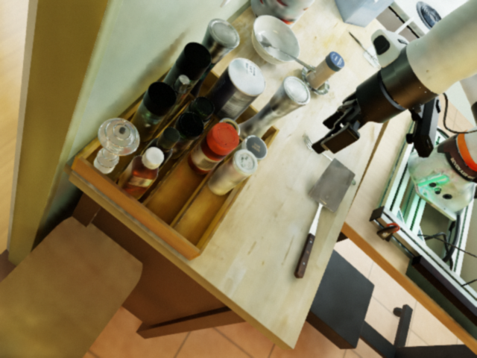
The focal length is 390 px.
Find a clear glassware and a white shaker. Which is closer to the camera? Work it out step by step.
Clear glassware: pixel (124, 135), depth ≈ 59.0 cm
White shaker: pixel (231, 178), depth ≈ 72.3 cm
Compare the depths: 59.0 < 72.3
Answer: clear glassware
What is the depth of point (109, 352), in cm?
140.2
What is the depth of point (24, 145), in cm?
63.7
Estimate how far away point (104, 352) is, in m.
1.39
